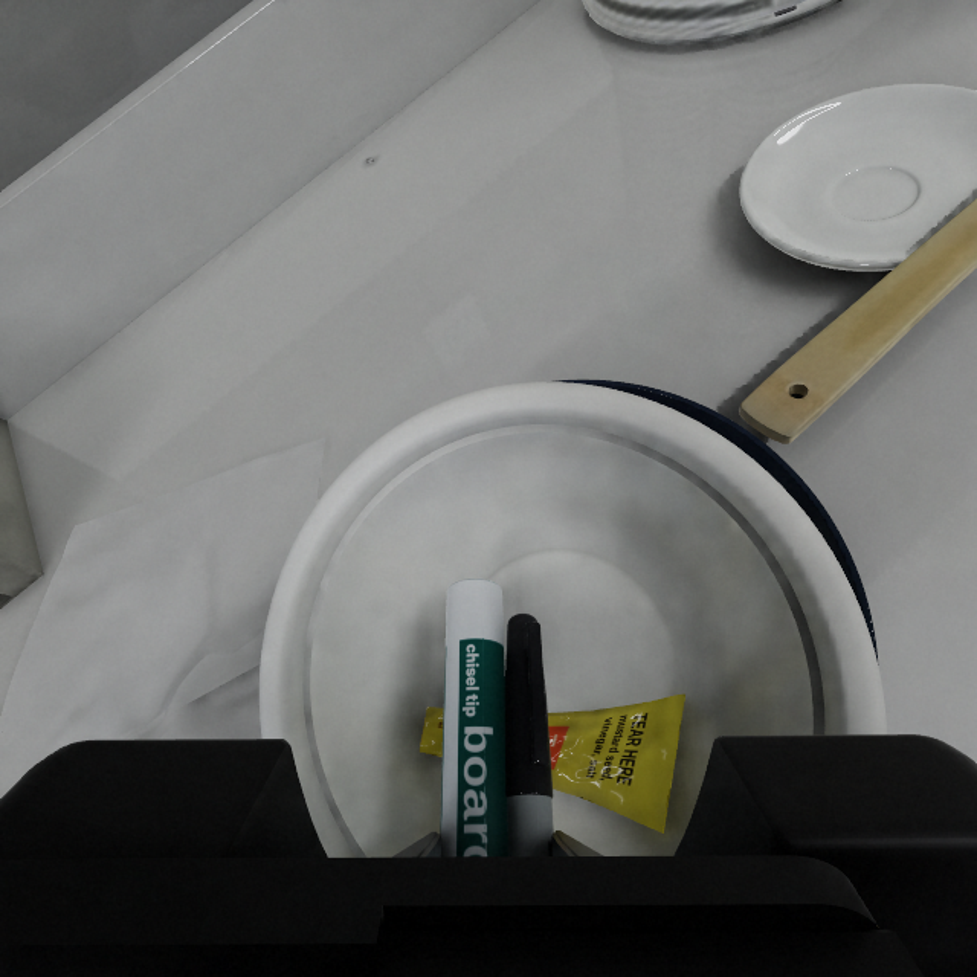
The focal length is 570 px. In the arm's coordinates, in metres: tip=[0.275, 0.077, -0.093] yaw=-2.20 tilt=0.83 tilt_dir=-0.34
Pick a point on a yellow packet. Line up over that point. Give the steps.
Yellow packet: at (615, 741)
Going straight down, the gripper lands at: (499, 846)
Offset right in the picture ~ 0.028 m
Offset up in the picture ~ 0.026 m
Picture right, in the arm's axes = (cos(yaw), sin(yaw)) = (cos(-2.20), sin(-2.20)) = (-0.589, -0.808)
Picture up, in the arm's axes = (-sin(yaw), cos(yaw)) = (0.808, -0.589)
Move = offset right * picture right + offset up * picture up = 0.028 * (-0.589, -0.808) + 0.026 * (0.808, -0.589) = (0.005, -0.038) m
New position = tip + move = (0.275, 0.077) + (0.005, -0.038) = (0.280, 0.039) m
Length of the move = sqrt(0.005**2 + (-0.038)**2) = 0.038 m
Lined up to begin with (within 0.02 m)? 0.038 >= 0.02, so no
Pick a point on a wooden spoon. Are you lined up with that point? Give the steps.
Wooden spoon: at (863, 332)
Going straight down, the gripper lands at: (499, 846)
Offset right in the picture ~ 0.140 m
Offset up in the picture ~ 0.173 m
Picture right, in the arm's axes = (cos(yaw), sin(yaw)) = (cos(-2.20), sin(-2.20)) = (-0.589, -0.808)
Picture up, in the arm's axes = (-sin(yaw), cos(yaw)) = (0.808, -0.589)
Move = offset right * picture right + offset up * picture up = 0.140 * (-0.589, -0.808) + 0.173 * (0.808, -0.589) = (0.057, -0.215) m
New position = tip + move = (0.275, 0.077) + (0.057, -0.215) = (0.332, -0.138) m
Length of the move = sqrt(0.057**2 + (-0.215)**2) = 0.222 m
Lined up (within 0.02 m)? 0.222 >= 0.02, so no
